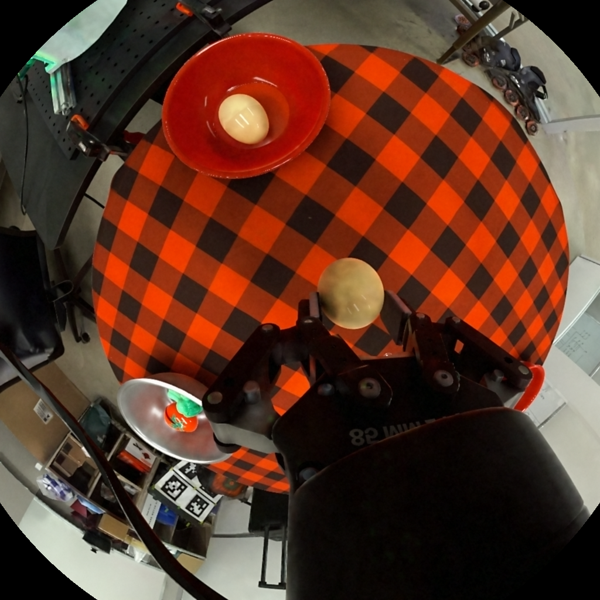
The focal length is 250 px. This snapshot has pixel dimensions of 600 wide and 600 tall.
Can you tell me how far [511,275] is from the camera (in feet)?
0.933

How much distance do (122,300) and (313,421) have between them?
0.363 meters

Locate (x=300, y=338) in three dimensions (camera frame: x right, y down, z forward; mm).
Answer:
(0, 19, 118)

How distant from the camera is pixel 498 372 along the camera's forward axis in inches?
3.16

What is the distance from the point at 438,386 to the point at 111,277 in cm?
40.0

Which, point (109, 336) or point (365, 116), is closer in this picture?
point (365, 116)

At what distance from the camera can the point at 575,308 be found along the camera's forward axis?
0.796 metres

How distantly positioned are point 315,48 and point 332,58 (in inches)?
0.94

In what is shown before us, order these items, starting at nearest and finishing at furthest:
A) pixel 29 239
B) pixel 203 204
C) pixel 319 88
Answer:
pixel 319 88 < pixel 203 204 < pixel 29 239

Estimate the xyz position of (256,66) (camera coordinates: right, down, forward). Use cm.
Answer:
(-4.7, -25.3, 18.4)

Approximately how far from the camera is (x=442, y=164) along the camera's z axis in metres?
0.235

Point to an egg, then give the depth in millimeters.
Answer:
(355, 296), 136 millimeters

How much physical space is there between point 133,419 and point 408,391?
17.06 inches

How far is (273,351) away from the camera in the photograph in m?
0.116

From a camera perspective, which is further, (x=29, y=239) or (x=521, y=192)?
(x=29, y=239)

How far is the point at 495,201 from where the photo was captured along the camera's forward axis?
24.5 centimetres

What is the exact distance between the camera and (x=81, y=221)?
0.948 metres

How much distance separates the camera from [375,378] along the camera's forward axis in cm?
7.4
